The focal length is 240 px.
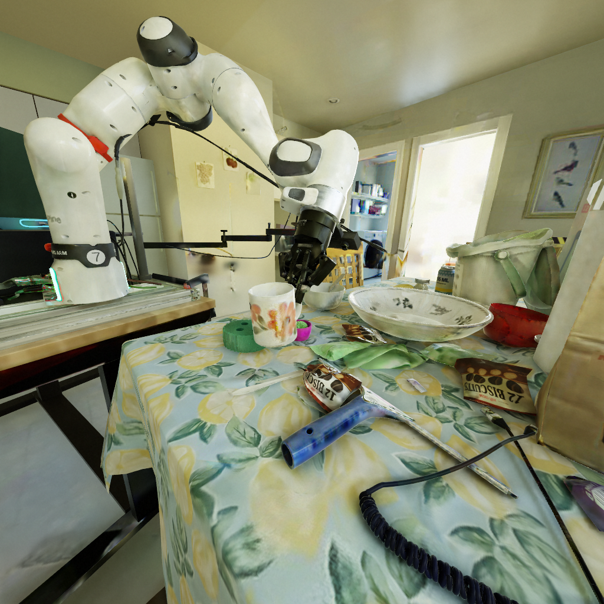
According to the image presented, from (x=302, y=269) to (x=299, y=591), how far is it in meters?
0.40

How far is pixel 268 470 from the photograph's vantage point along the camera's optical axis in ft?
0.83

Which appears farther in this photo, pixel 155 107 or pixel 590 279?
pixel 155 107

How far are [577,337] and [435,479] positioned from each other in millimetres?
209

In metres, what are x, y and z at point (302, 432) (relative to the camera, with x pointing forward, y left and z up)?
(0.267, -0.001, -0.143)

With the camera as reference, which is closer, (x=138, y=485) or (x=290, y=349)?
(x=290, y=349)

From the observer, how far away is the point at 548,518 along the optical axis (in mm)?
217

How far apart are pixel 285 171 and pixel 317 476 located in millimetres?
502

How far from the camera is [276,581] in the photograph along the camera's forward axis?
174 millimetres

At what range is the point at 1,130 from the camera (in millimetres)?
656

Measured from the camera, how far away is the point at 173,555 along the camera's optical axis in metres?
0.31

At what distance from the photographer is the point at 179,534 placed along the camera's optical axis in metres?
0.29

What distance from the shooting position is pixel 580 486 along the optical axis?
0.773ft

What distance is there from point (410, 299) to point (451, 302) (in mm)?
111

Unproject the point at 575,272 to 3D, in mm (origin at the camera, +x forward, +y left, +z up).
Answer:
(364, -411, 44)

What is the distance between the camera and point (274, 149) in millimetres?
491

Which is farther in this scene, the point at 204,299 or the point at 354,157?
the point at 204,299
